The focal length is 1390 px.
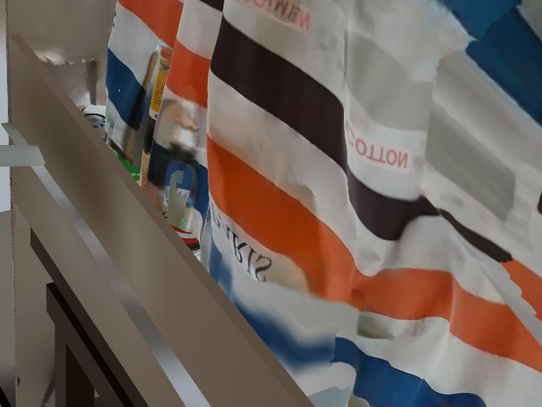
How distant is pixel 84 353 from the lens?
6.890ft

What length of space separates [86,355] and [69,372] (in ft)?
0.555

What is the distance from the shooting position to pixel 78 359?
84.04 inches

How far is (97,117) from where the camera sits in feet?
7.080

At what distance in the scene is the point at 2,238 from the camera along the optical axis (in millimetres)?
2975

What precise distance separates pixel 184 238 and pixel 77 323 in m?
0.315

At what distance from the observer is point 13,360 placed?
2.655 meters

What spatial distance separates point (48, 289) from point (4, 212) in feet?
2.943

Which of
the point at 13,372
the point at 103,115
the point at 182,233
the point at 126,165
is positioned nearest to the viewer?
the point at 182,233

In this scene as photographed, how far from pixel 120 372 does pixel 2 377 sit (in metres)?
0.675

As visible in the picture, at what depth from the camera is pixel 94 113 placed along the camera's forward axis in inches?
85.35

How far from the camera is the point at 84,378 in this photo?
226.9 centimetres

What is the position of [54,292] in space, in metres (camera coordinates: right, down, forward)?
(-0.341, 0.140, 2.187)

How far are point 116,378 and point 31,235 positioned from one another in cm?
35.1

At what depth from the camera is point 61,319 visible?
7.113 ft

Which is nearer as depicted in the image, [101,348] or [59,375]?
[101,348]

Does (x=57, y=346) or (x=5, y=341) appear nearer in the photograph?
(x=57, y=346)

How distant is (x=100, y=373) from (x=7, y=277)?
0.874m

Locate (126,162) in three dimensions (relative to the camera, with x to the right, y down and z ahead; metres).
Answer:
(-0.210, -0.059, 2.030)

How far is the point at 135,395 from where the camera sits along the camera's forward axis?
1969mm

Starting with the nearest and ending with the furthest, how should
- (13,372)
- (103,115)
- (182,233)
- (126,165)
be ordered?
(182,233) < (126,165) < (103,115) < (13,372)

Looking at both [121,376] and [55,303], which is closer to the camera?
[121,376]

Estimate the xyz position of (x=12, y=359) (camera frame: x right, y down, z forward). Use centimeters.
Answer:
(-49.4, 29.8, 265.7)
